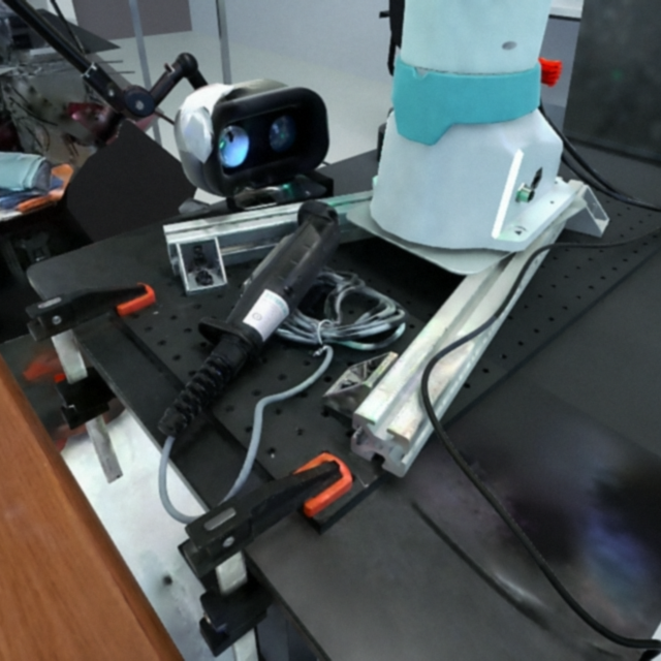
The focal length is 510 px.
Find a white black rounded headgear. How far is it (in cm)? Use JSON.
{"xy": [232, 144], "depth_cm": 53.0}
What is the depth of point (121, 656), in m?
0.23
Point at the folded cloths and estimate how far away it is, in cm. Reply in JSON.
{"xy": [7, 190], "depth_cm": 124.7}
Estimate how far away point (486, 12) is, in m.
0.36
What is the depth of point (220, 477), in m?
0.34
